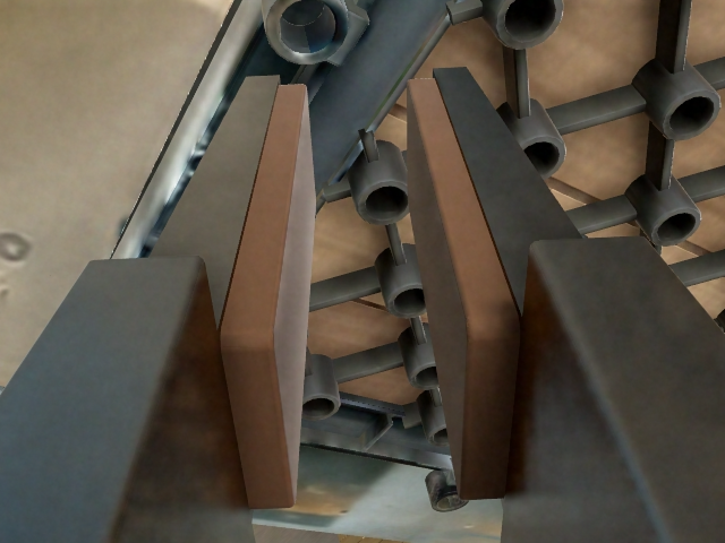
Of the two, the spot at pixel (x=401, y=7) and the spot at pixel (x=279, y=414), which one is farther back?
=> spot at pixel (x=401, y=7)
I need the actual distance from the spot at pixel (x=333, y=97) to the spot at pixel (x=663, y=138), not the on-screen one. Answer in inches. Number only.
=> 2.6
In this photo, does the spot at pixel (x=663, y=138) lie less than 4 inches from the point the shot was taken from? Write 1 for yes and 0 for no.
=> 0
What depth does the camera see the spot at pixel (x=159, y=146) at in inches? Number only.
=> 5.8
